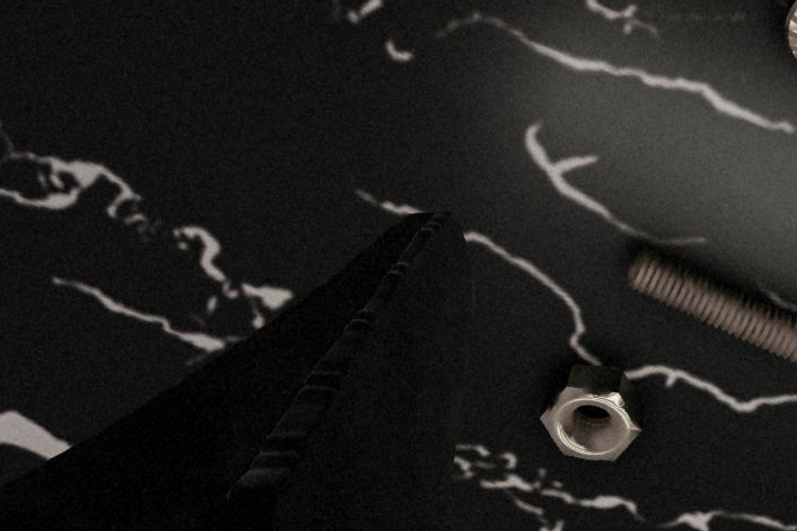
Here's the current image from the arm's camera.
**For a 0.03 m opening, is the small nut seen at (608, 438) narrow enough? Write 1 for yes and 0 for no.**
1

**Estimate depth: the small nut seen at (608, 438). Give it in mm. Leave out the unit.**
237

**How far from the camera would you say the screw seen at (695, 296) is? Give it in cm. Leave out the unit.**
22.3

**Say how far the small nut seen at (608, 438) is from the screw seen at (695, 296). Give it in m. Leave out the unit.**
0.028

